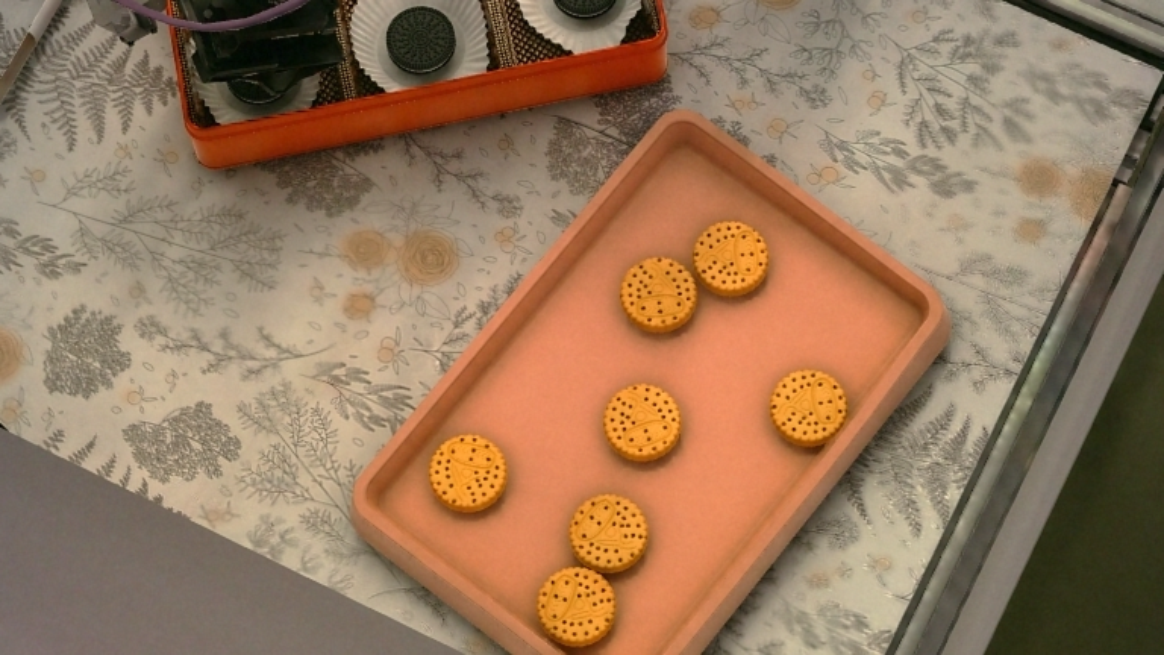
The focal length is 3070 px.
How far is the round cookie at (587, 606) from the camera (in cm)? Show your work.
True span ≈ 5.0 cm
Edges: (536, 606), (616, 606)
Apparent span = 616 − 536 = 80 px
Depth = focal length × true span / apparent span = 3070 × 5.0 / 80 = 191.9 cm
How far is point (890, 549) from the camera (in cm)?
194.0
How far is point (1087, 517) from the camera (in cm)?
273.0
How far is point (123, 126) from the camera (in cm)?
205.1
